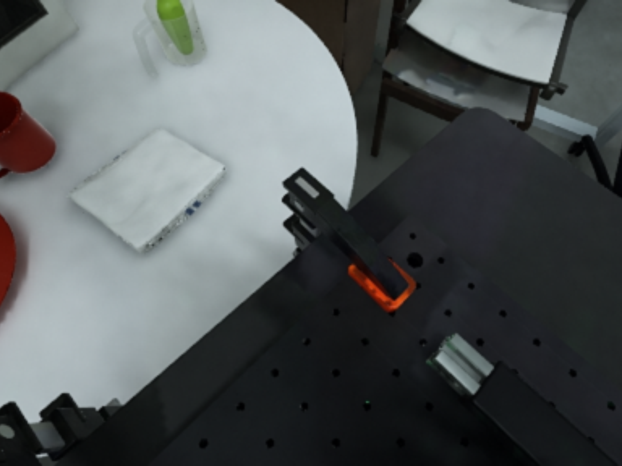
What distance separates pixel (305, 199) from the camera? It's 219 mm away.
Find the distance between the clear measuring cup seen at (187, 41) and pixel (143, 180). 262 mm or so.
Could you tell me how far apart pixel (298, 382) and the red mug seen at (2, 120) really are? About 619 mm apart.
Estimate how far from the lens the red mug seen at (2, 120) is. The camera is 560 mm from the red mug seen at (2, 120).
Using depth, how far is pixel (41, 248) from pixel (305, 199)? Best guess: 469 mm.
what is distance of the clear measuring cup seen at (187, 41) to the camera Maybe 615 mm.
Along the viewing direction, how far away is pixel (59, 360)? The camera is 451 mm from pixel (59, 360).
Q: distance between pixel (59, 360) and pixel (28, 465)? About 319 mm.
